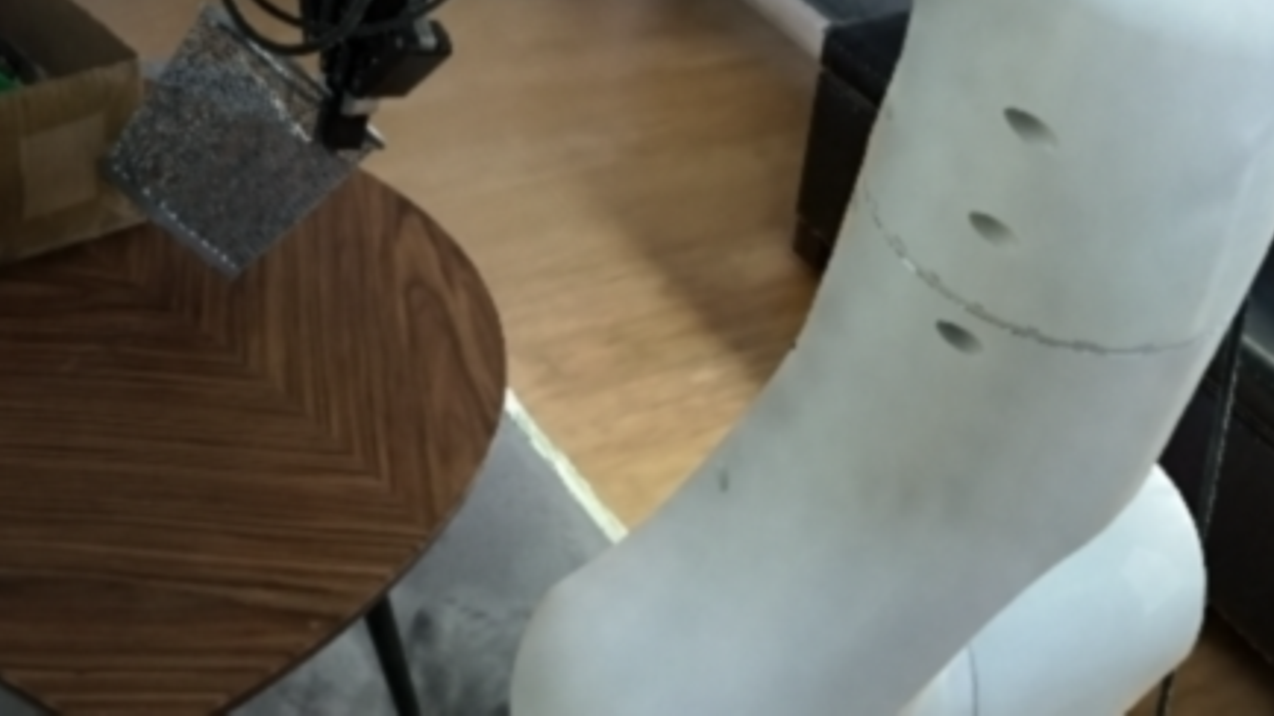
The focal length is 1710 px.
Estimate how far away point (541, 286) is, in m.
2.671
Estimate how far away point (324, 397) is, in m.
0.905
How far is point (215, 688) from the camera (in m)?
0.733
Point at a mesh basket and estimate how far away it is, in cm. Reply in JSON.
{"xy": [139, 186], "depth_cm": 95.2}
